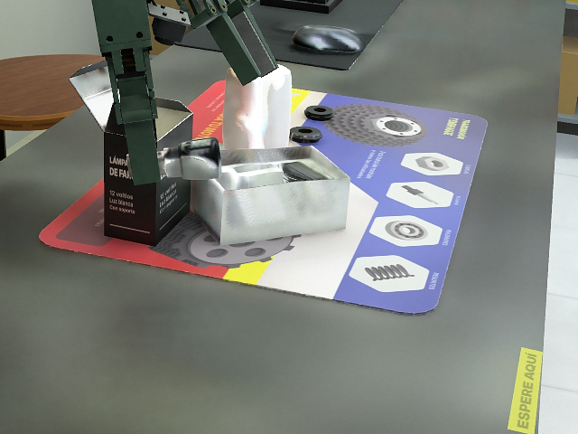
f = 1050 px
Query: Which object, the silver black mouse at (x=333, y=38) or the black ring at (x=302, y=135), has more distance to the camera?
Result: the silver black mouse
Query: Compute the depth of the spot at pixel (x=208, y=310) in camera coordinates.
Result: 918 mm
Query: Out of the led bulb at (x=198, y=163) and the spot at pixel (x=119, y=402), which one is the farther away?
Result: the led bulb at (x=198, y=163)
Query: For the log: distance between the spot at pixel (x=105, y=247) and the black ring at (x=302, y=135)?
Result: 378 mm
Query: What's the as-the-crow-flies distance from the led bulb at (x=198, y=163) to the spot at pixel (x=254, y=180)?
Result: 186 mm
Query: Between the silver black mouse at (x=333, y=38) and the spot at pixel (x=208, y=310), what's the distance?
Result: 867 mm
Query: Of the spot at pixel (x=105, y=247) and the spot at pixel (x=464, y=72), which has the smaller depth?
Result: the spot at pixel (x=105, y=247)
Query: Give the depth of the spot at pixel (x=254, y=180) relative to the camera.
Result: 1087 mm
